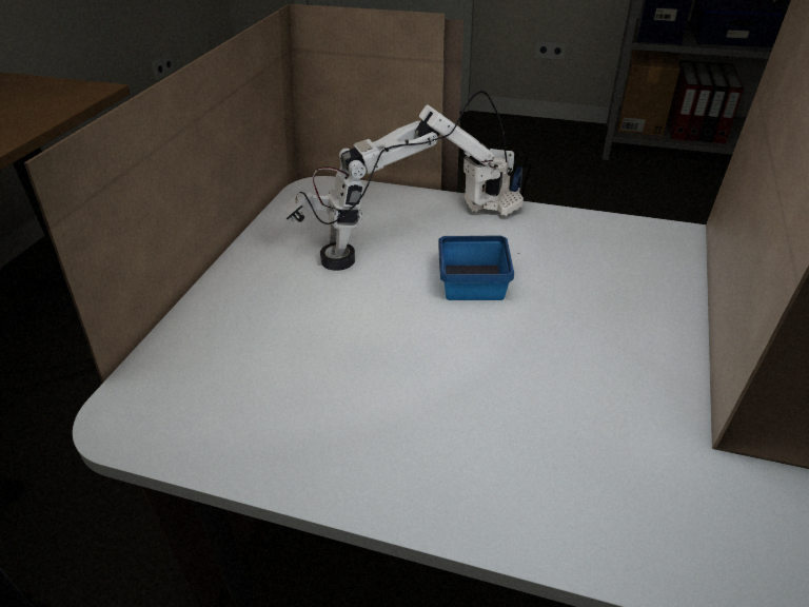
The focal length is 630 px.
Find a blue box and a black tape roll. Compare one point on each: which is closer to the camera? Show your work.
Blue box: at (489, 275), depth ≈ 94.4 cm
Black tape roll: at (329, 265), depth ≈ 105.0 cm
Comparison: 94.4 < 105.0
Answer: blue box
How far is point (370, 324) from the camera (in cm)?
94.6
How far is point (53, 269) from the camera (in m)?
2.294
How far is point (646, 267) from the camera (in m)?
1.047
